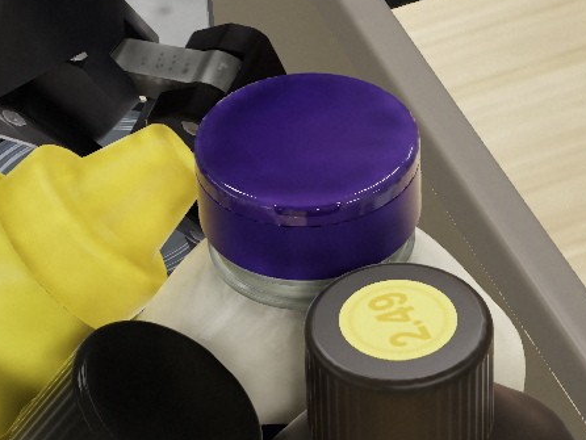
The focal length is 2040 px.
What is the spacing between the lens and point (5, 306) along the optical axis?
39.5 centimetres

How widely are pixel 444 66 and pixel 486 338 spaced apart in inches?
13.88

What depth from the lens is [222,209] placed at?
35.4 cm

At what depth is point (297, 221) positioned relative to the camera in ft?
1.141

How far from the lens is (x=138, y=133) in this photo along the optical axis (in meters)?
0.411

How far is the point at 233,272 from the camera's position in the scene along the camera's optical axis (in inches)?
14.46

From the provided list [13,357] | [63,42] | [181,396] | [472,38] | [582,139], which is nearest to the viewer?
[181,396]

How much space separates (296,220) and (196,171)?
23mm

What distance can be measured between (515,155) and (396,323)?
312 mm

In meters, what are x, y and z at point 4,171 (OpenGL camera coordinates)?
(-0.082, 0.014, -0.579)

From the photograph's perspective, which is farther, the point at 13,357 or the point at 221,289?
the point at 13,357

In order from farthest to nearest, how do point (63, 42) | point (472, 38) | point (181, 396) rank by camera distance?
point (472, 38)
point (63, 42)
point (181, 396)

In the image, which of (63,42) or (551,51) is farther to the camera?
(551,51)

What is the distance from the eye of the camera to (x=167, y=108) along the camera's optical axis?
463 millimetres

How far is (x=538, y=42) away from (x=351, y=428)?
37.0 centimetres

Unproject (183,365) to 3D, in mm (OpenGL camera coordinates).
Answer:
(-20, -26, -365)

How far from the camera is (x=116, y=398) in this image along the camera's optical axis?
349 mm

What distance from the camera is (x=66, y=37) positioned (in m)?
0.453

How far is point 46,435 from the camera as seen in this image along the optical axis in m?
0.352

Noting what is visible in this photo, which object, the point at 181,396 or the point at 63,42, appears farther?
the point at 63,42

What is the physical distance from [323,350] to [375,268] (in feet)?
0.070

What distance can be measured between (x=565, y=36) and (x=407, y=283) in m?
0.358

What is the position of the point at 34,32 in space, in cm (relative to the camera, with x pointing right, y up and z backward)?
(-5.6, 4.1, -44.3)
